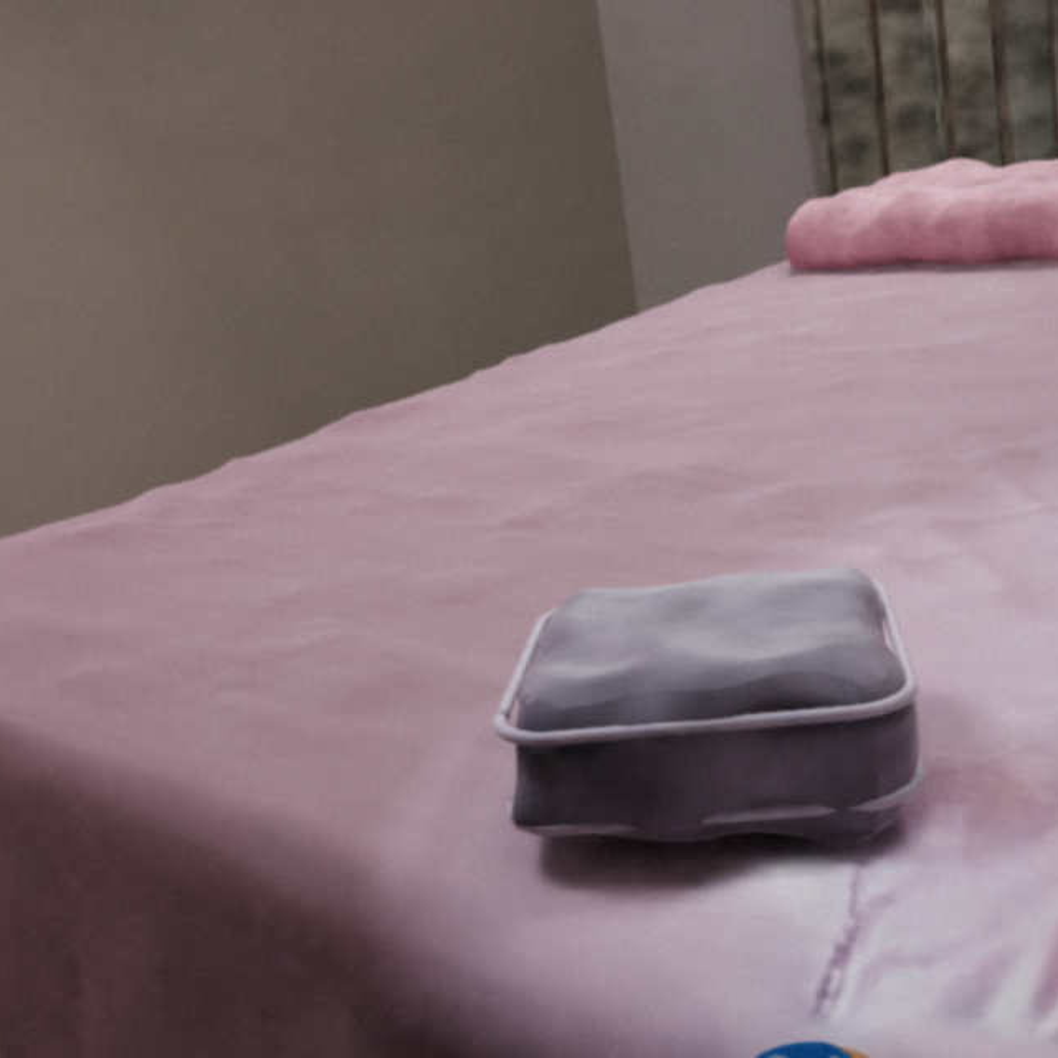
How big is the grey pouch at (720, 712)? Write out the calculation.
True size ~ 17.1 cm
Endpoints: (496, 730), (915, 698)
Apparent size = sqrt((915 - 496)**2 + (730 - 698)**2) = 420 px
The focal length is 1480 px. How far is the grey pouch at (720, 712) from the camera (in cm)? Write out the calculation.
Distance from the camera = focal length * true size / apparent size = 1480 * 17.1 / 420 = 60.3 cm
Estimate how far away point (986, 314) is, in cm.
162.7
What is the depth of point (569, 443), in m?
1.410
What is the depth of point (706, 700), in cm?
59.7
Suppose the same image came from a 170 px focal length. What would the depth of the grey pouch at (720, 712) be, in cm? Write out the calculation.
Distance from the camera = focal length * true size / apparent size = 170 * 17.1 / 420 = 6.9 cm
